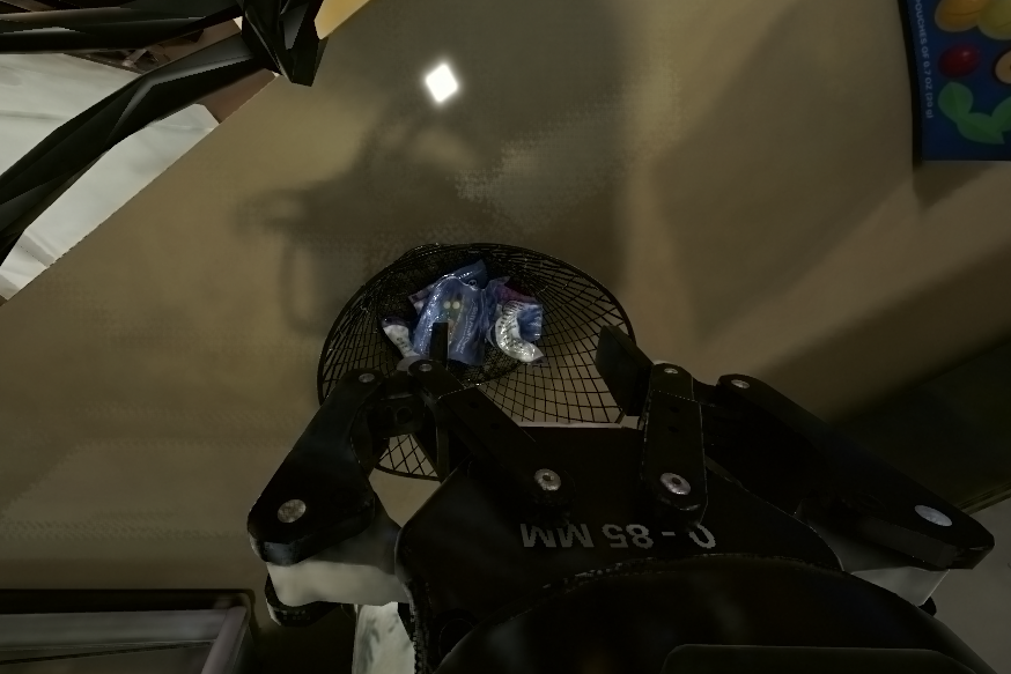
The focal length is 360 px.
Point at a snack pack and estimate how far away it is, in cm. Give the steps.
Pixel: (514, 335)
Endpoints: (484, 323), (541, 318)
Apparent size = √((541 − 484)² + (323 − 318)²) = 57 px
Actual size ≈ 4.2 cm
Distance = focal length × actual size ÷ apparent size = 360 × 4.2 ÷ 57 = 26.5 cm
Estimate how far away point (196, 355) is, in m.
0.313
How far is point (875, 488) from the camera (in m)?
0.078
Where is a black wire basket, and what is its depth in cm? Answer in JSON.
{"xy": [434, 251], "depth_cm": 18.2}
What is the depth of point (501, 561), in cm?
6.4
